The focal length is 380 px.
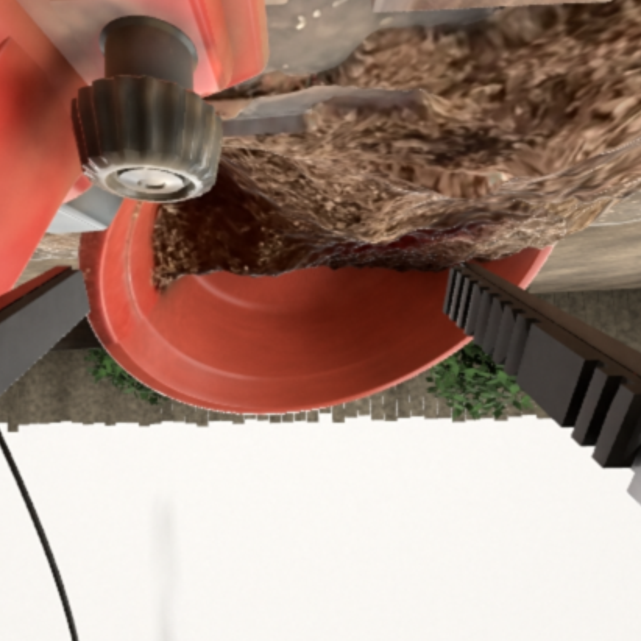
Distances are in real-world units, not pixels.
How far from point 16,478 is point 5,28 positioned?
0.444m

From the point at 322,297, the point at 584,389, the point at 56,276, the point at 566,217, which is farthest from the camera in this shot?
the point at 322,297

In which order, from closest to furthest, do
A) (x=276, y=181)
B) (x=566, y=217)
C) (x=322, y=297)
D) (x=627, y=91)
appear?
(x=627, y=91) < (x=276, y=181) < (x=566, y=217) < (x=322, y=297)

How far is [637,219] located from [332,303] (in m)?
1.268

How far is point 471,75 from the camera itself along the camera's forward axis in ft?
0.661

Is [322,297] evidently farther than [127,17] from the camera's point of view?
Yes

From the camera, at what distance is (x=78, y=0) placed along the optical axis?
91 mm

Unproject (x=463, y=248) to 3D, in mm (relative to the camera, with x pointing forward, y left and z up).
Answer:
(613, -213, 115)

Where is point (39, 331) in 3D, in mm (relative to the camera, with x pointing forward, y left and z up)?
(71, 57, -2)

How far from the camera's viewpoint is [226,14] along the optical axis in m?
0.116

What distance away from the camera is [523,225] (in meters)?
0.483

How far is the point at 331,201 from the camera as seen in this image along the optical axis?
1.291ft

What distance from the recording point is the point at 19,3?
0.088 meters

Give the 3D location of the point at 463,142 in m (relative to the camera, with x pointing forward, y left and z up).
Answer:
(0.257, -0.091, 0.118)

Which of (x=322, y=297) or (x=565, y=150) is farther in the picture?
(x=322, y=297)

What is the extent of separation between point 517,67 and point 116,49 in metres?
0.192

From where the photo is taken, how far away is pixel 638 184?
369 mm

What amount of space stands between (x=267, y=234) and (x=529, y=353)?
0.482 m

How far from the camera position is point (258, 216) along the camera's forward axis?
19.57 inches

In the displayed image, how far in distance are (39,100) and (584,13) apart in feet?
0.702

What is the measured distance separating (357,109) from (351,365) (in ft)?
2.237

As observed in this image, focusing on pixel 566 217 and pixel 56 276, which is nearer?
pixel 56 276

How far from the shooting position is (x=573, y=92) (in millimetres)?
221
